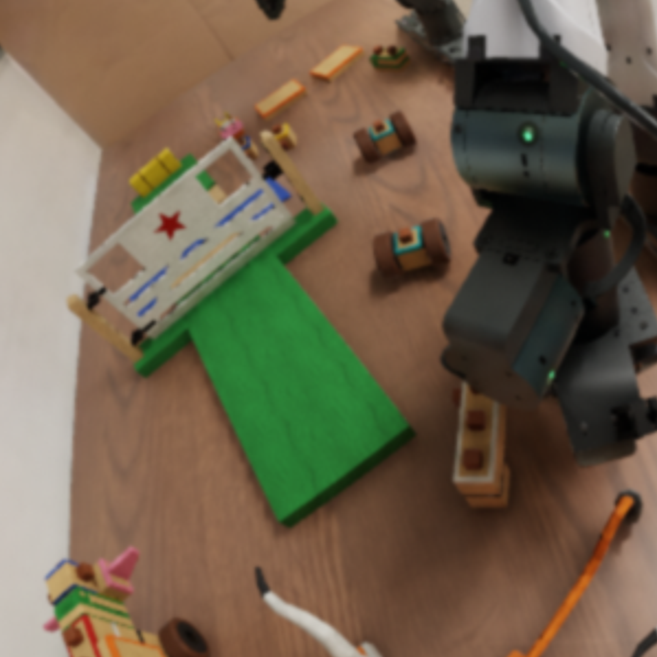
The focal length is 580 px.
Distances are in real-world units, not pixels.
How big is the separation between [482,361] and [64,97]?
1.34m

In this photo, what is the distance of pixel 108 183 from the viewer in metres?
1.23

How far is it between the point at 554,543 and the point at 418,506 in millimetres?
126

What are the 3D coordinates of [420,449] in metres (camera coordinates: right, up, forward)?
(0.086, -0.109, 0.516)

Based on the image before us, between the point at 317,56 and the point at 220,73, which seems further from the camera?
the point at 220,73

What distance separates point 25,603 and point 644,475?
2.054 ft

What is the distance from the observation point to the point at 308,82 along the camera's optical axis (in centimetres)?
104.2

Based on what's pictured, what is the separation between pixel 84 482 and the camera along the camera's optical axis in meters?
0.69

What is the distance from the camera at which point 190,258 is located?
705 mm

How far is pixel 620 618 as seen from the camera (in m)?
0.35

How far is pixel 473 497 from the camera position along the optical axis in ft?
1.44

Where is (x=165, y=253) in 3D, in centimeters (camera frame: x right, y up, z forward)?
(-19.9, 9.3, 68.5)

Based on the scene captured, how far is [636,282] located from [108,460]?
0.63 metres

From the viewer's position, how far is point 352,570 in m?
0.47

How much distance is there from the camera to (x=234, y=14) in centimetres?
123.0

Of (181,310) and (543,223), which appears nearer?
(543,223)

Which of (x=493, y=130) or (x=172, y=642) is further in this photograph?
(x=172, y=642)

